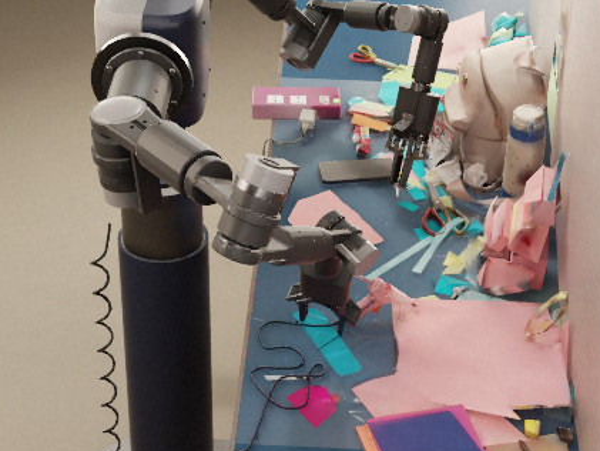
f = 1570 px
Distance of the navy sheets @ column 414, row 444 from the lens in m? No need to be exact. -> 2.7 meters.
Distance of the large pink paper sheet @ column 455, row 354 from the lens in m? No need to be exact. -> 2.9 meters.
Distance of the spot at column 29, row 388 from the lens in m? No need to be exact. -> 3.9 meters.
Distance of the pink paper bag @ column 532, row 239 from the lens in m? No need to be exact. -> 3.0 meters.
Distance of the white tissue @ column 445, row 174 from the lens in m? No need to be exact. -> 3.4 meters.
